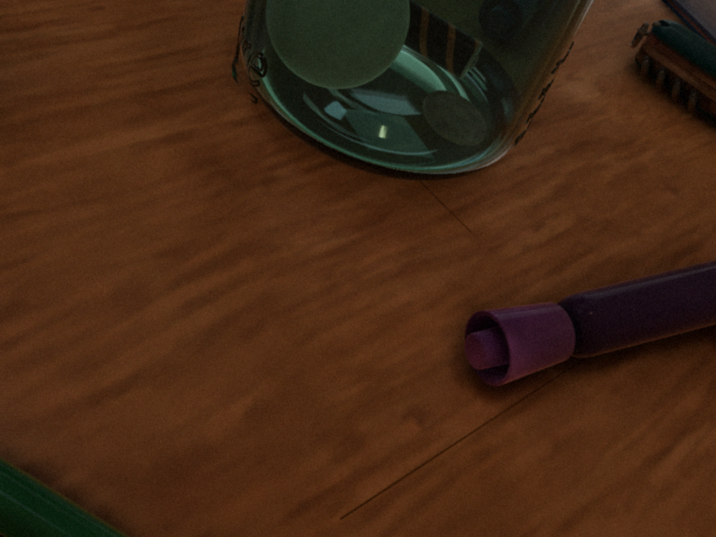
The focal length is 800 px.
<question>For this photo, is the spot at pixel (581,445) or the teal pocket knife located at (691,59) closer to the camera?</question>
<answer>The spot at pixel (581,445) is the nearer one.</answer>
<question>Now determine: the spot at pixel (247,379) or the spot at pixel (506,242), which is farther from the camera?</question>
<answer>My answer is the spot at pixel (506,242).</answer>
<question>Find which of the spot at pixel (632,3) and the spot at pixel (96,315) lies farther from the camera.</question>
<answer>I think the spot at pixel (632,3).</answer>
<question>whether the spot at pixel (317,489) is farther from the viewer than the spot at pixel (247,243)
Reply YES or NO.</question>
<answer>NO.</answer>
<question>Kindly provide the distance between the spot at pixel (247,243) and the teal pocket knife located at (691,59). I need it in inches. No need to be exact.</question>
<answer>It's about 8 inches.</answer>
<question>Distance from the spot at pixel (247,379) to the spot at pixel (506,242)? I need it in inches. No need to be exact.</question>
<answer>Somewhere around 4 inches.</answer>
<question>Could you work out the distance between the spot at pixel (632,3) and the spot at pixel (317,489)? I need it in inches. No need to be exact.</question>
<answer>About 12 inches.</answer>
